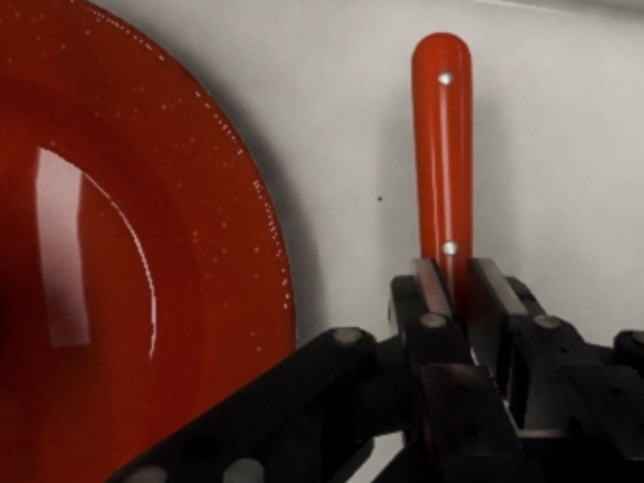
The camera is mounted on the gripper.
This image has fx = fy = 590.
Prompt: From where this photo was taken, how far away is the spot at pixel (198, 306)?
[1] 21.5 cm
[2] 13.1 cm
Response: [1] 21.5 cm

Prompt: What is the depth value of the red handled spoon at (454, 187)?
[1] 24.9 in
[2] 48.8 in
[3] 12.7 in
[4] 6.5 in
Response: [4] 6.5 in

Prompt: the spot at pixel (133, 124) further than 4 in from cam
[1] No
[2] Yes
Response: [2] Yes

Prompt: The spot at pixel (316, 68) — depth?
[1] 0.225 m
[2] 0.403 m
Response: [1] 0.225 m

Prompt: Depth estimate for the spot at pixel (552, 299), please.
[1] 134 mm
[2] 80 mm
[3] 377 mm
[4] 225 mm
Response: [4] 225 mm

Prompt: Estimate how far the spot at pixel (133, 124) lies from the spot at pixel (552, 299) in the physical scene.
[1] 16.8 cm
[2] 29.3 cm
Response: [1] 16.8 cm

